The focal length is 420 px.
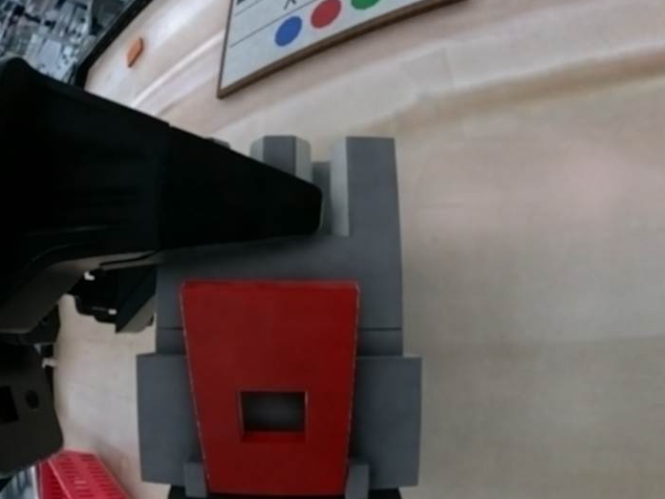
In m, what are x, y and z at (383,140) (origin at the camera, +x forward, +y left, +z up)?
(0.099, -0.013, 0.027)

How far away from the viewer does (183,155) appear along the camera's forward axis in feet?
0.269

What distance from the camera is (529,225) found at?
0.139 meters

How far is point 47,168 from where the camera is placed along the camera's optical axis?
78 mm

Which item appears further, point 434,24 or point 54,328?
point 434,24

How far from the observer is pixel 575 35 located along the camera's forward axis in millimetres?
133

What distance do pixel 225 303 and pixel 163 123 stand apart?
4.5cm

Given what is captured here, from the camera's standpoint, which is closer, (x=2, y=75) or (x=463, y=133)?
(x=2, y=75)

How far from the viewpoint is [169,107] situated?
1.013 ft

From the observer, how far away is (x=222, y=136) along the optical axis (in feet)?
0.838

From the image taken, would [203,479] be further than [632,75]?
No

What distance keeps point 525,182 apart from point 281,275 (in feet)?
0.333

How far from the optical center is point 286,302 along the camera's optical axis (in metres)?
0.063

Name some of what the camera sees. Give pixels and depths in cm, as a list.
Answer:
- red block (247, 408): 8.2 cm

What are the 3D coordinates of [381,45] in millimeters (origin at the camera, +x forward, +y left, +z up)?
(190, -25, 101)

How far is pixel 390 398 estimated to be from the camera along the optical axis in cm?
8.5

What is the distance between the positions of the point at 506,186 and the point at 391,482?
0.111m

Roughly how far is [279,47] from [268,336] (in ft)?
0.696
